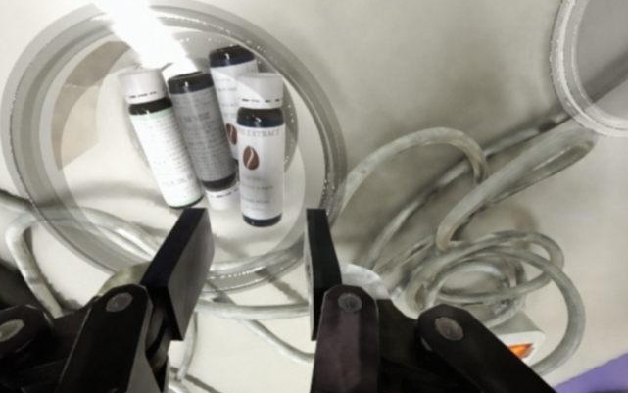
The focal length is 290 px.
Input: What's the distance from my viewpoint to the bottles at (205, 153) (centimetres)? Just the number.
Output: 15.7
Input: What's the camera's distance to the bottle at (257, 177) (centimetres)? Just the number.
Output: 14.5
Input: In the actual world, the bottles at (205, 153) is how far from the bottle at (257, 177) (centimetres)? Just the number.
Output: 3.6
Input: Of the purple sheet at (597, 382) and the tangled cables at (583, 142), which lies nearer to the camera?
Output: tangled cables
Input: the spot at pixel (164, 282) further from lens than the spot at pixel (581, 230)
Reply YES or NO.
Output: NO.
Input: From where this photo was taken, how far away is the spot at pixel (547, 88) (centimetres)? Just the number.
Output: 20.9
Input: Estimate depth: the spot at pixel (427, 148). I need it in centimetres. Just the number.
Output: 21.5
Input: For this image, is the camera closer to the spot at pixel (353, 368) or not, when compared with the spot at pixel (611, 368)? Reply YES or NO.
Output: YES.
